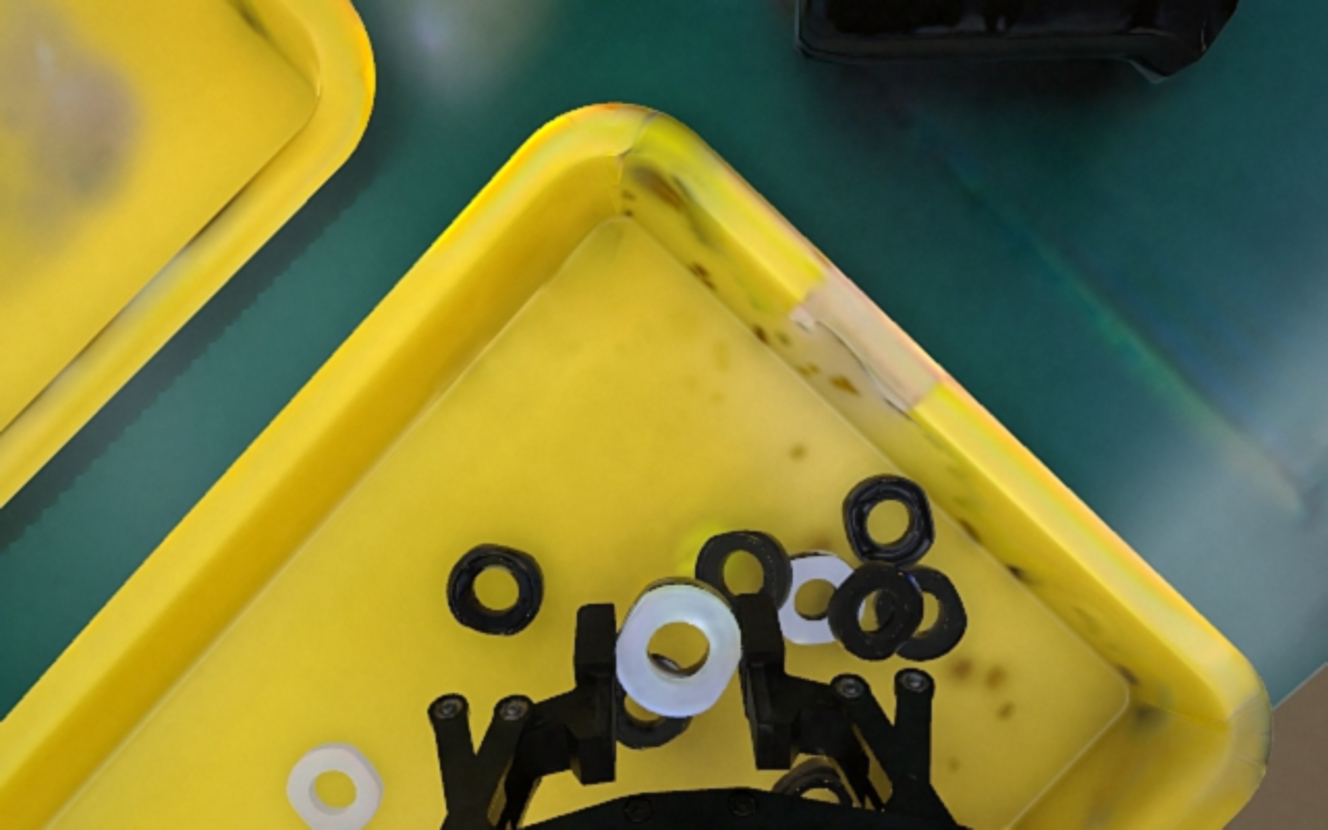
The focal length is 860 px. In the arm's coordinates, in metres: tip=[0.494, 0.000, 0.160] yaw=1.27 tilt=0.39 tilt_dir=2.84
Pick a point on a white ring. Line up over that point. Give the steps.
White ring: at (816, 569)
Going straight down, the gripper lands at: (668, 560)
Gap right in the image ≈ 0.041 m
Gap up in the image ≈ -0.002 m
Image right, in the arm's axes = (cos(yaw), sin(yaw)) = (cos(1.27), sin(1.27)) = (0.296, 0.955)
Image up, in the arm's axes = (-sin(yaw), cos(yaw)) = (-0.955, 0.296)
Move = gap right * image right + gap up * image up = 0.041 * (0.296, 0.955) + (-0.002) * (-0.955, 0.296) = (0.014, 0.039) m
Goal = tip + move = (0.494, 0.000) + (0.014, 0.039) = (0.508, 0.039) m
Length of the move = sqrt(0.014^2 + 0.039^2) = 0.041 m
Lined up already (within 0.02 m)? 0.041 >= 0.02, so no
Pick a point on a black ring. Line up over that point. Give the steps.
Black ring: at (521, 571)
Going straight down, the gripper lands at: (668, 560)
Gap right in the image ≈ -0.041 m
Gap up in the image ≈ 0.002 m
Image right, in the arm's axes = (cos(yaw), sin(yaw)) = (cos(1.27), sin(1.27)) = (0.296, 0.955)
Image up, in the arm's axes = (-sin(yaw), cos(yaw)) = (-0.955, 0.296)
Move = gap right * image right + gap up * image up = -0.041 * (0.296, 0.955) + 0.002 * (-0.955, 0.296) = (-0.014, -0.039) m
Goal = tip + move = (0.494, 0.000) + (-0.014, -0.039) = (0.480, -0.039) m
Length of the move = sqrt((-0.014)^2 + (-0.039)^2) = 0.041 m
Lined up already (within 0.02 m)? 0.041 >= 0.02, so no
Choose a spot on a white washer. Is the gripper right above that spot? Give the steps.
White washer: at (339, 816)
Going straight down, the gripper lands at: (668, 560)
Gap right in the image ≈ -0.100 m
Gap up in the image ≈ -0.069 m
Image right, in the arm's axes = (cos(yaw), sin(yaw)) = (cos(1.27), sin(1.27)) = (0.296, 0.955)
Image up, in the arm's axes = (-sin(yaw), cos(yaw)) = (-0.955, 0.296)
Move = gap right * image right + gap up * image up = -0.100 * (0.296, 0.955) + (-0.069) * (-0.955, 0.296) = (0.036, -0.116) m
Goal = tip + move = (0.494, 0.000) + (0.036, -0.116) = (0.530, -0.116) m
Length of the move = sqrt(0.036^2 + (-0.116)^2) = 0.121 m
Lined up (within 0.02 m)? 0.121 >= 0.02, so no
